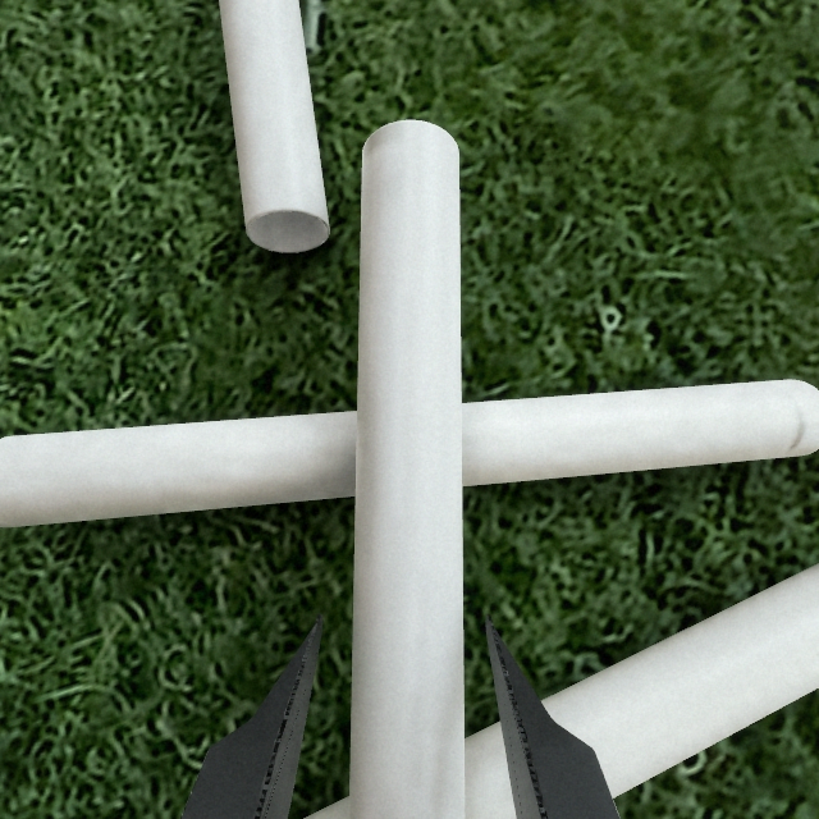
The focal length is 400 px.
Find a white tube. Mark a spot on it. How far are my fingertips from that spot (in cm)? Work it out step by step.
Where the fingertips would meet: pixel (404, 622), depth ~ 10.4 cm
White tube: pixel (421, 741), depth ~ 9.2 cm
Ahead = object depth - fingertip depth = 9.2 - 10.4 = -1.2 cm
Right of the fingertips ~ 0.4 cm
Down from the fingertips ~ 2.1 cm
Distance = sqrt(ahead**2 + right**2 + down**2) = sqrt((-1.2)**2 + 0.4**2 + 2.1**2) = 2.5 cm
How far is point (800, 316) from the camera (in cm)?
17.8
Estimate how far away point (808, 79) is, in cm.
19.1
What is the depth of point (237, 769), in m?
0.066
